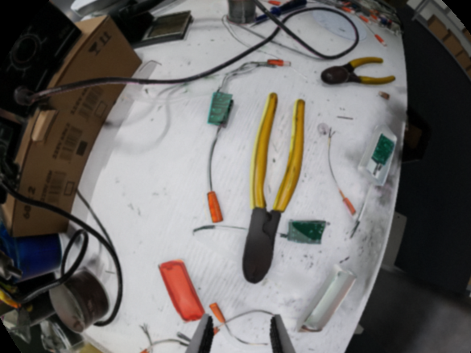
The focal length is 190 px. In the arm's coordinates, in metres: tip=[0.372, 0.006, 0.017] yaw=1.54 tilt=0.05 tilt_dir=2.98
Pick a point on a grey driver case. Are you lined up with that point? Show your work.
Grey driver case: pixel (318, 306)
Spot straight below the gripper: (242, 297)
Error right in the picture ≈ 0.083 m
Error up in the picture ≈ -0.017 m
Picture right, in the arm's axes = (cos(yaw), sin(yaw)) = (cos(1.54), sin(1.54)) = (0.031, 1.000)
Picture up, in the arm's axes = (-sin(yaw), cos(yaw)) = (-1.000, 0.031)
Move = error right * picture right + error up * picture up = 0.083 * (0.031, 1.000) + (-0.017) * (-1.000, 0.031) = (0.020, 0.082) m
New position = tip + move = (0.372, 0.006) + (0.020, 0.082) = (0.392, 0.088) m
Length of the move = sqrt(0.020^2 + 0.082^2) = 0.084 m
Lined up (within 0.02 m)? 0.084 >= 0.02, so no
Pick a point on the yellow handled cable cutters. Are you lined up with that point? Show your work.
Yellow handled cable cutters: pixel (254, 257)
Spot straight below the gripper: (242, 297)
Error right in the picture ≈ 0.012 m
Error up in the picture ≈ 0.047 m
Picture right, in the arm's axes = (cos(yaw), sin(yaw)) = (cos(1.54), sin(1.54)) = (0.031, 1.000)
Picture up, in the arm's axes = (-sin(yaw), cos(yaw)) = (-1.000, 0.031)
Move = error right * picture right + error up * picture up = 0.012 * (0.031, 1.000) + 0.047 * (-1.000, 0.031) = (-0.047, 0.013) m
New position = tip + move = (0.372, 0.006) + (-0.047, 0.013) = (0.325, 0.019) m
Length of the move = sqrt((-0.047)^2 + 0.013^2) = 0.049 m
Lined up (within 0.02 m)? 0.049 >= 0.02, so no
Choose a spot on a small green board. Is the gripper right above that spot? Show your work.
Small green board: pixel (298, 232)
Spot straight below the gripper: (242, 297)
Error right in the picture ≈ 0.051 m
Error up in the picture ≈ 0.071 m
Picture right, in the arm's axes = (cos(yaw), sin(yaw)) = (cos(1.54), sin(1.54)) = (0.031, 1.000)
Picture up, in the arm's axes = (-sin(yaw), cos(yaw)) = (-1.000, 0.031)
Move = error right * picture right + error up * picture up = 0.051 * (0.031, 1.000) + 0.071 * (-1.000, 0.031) = (-0.069, 0.053) m
New position = tip + move = (0.372, 0.006) + (-0.069, 0.053) = (0.303, 0.059) m
Length of the move = sqrt((-0.069)^2 + 0.053^2) = 0.087 m
Lined up (within 0.02 m)? 0.087 >= 0.02, so no
